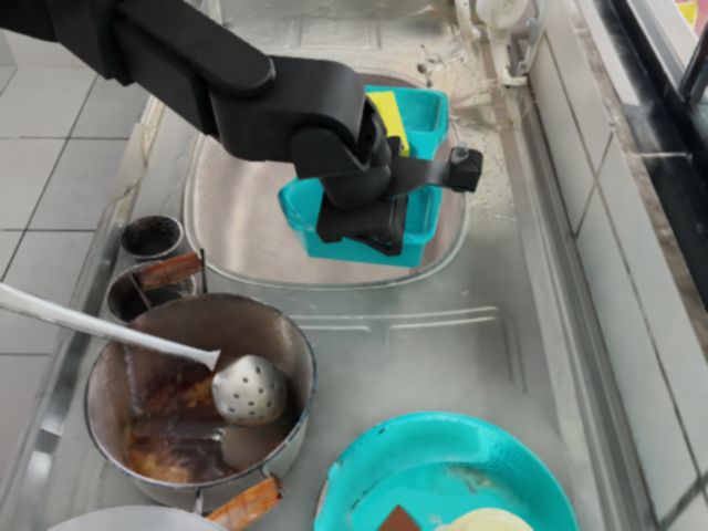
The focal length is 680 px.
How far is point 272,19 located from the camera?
42.92 inches

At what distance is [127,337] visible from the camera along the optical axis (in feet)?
1.872

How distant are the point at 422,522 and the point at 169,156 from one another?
1.779ft

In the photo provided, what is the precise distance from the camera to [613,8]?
29.57 inches

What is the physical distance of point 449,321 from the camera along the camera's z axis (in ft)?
2.250

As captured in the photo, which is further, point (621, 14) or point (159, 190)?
point (159, 190)

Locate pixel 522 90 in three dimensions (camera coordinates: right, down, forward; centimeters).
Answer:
(22.4, -23.3, 91.0)

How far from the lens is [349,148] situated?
1.670 ft

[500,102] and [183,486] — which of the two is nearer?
[183,486]

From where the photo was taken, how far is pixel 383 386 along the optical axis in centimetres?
63.4

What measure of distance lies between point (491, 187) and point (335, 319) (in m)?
0.272

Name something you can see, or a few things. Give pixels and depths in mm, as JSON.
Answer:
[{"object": "small dark round cup", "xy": [147, 232], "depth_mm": 757}, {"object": "white tap", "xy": [468, 42], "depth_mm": 864}, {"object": "metal skimmer", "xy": [243, 382], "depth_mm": 597}]

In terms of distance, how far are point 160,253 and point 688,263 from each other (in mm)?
491

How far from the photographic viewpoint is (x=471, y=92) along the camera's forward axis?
95.8cm

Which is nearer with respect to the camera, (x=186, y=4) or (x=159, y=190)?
(x=186, y=4)

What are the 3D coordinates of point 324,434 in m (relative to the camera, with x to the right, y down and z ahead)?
(-0.026, 0.148, 0.600)

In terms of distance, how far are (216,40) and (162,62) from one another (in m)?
0.046

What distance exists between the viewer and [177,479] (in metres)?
0.569
